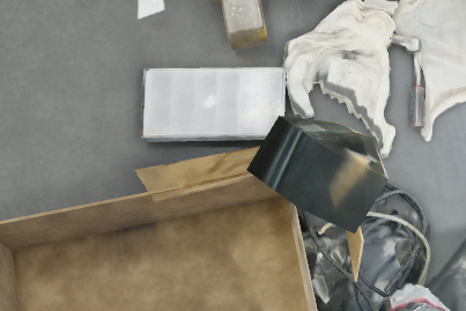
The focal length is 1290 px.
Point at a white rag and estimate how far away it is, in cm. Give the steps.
Pixel: (365, 30)
Edges: (286, 77), (388, 78)
Apparent span = sqrt((388 - 286)**2 + (78 - 77)**2) = 102 px
True span ~ 15.2 cm
Distance = focal length * true span / apparent span = 1290 * 15.2 / 102 = 192.2 cm
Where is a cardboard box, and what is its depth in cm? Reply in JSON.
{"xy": [98, 286], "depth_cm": 185.2}
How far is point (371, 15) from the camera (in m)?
1.93
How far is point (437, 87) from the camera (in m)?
1.94
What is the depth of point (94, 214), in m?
1.77
